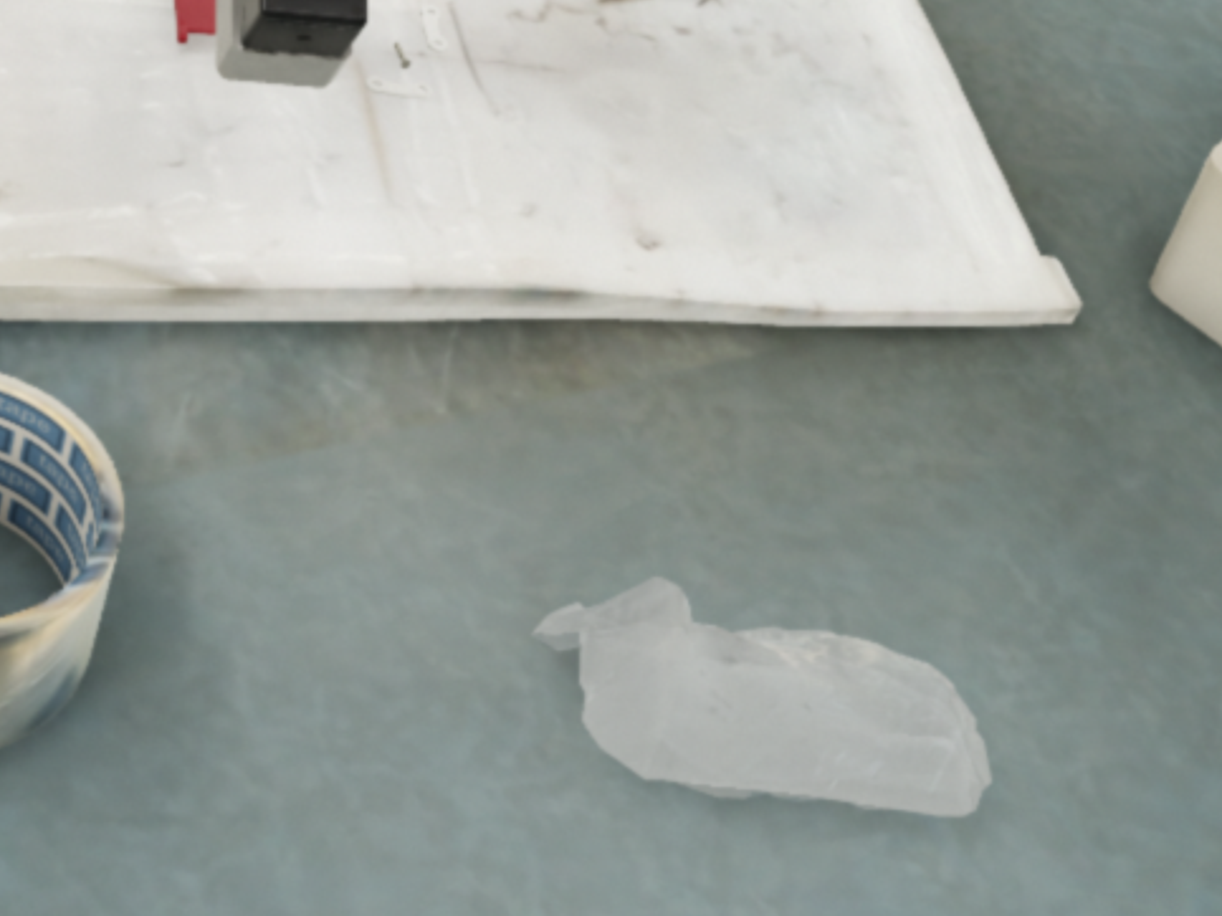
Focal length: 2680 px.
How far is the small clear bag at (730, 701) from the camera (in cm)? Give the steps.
Real span ≈ 12.4 cm
Edges: (541, 644), (991, 781)
Apparent span = √((991 - 541)² + (781 - 644)²) = 470 px
Distance = focal length × real span / apparent span = 2680 × 12.4 / 470 = 70.7 cm
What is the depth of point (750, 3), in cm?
92.8
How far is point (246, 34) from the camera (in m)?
0.701
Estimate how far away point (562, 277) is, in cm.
80.5
